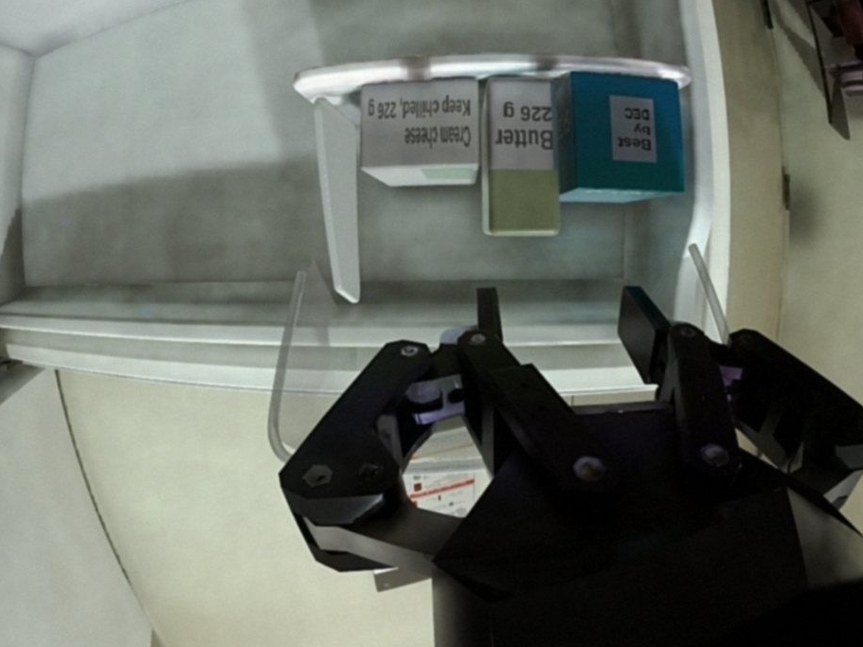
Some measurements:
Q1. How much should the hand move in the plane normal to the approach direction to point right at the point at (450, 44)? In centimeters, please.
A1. Left 4.9 centimeters and up 11.9 centimeters.

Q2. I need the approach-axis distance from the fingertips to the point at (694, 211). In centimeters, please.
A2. 7.5 centimeters.

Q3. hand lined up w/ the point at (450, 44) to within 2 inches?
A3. No.

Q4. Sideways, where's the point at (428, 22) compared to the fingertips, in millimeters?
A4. Left 65 millimeters.

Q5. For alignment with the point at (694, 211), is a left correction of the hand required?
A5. No.

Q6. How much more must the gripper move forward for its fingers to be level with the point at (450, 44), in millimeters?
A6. 172 millimeters.

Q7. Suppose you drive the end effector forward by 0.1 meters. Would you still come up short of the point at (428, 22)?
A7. Yes.

